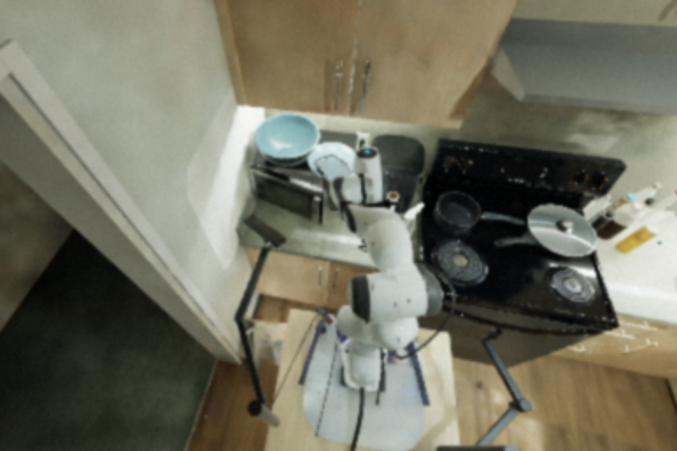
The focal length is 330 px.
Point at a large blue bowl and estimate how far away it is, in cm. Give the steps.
Pixel: (272, 134)
Edges: (254, 140), (318, 140)
Apparent span = 318 - 254 = 64 px
True span ≈ 29.8 cm
Distance = focal length × true span / apparent span = 330 × 29.8 / 64 = 153.7 cm
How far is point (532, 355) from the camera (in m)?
1.748
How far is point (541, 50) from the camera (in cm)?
93.0
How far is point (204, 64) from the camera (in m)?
1.045
